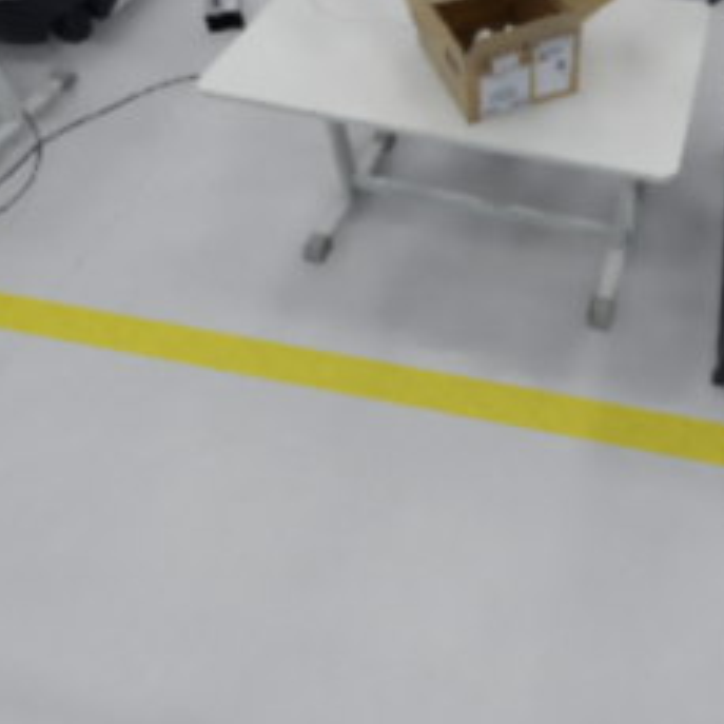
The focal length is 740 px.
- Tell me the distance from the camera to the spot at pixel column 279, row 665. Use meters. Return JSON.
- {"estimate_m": 1.54}
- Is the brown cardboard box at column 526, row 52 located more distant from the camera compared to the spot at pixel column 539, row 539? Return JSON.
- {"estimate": false}
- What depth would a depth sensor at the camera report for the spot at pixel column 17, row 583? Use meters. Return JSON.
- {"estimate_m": 1.73}
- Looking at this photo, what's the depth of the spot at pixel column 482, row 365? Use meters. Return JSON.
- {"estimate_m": 1.76}
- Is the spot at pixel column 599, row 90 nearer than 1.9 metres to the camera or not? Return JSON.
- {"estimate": true}
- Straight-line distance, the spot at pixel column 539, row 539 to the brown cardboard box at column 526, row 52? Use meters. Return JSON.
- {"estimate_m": 0.95}
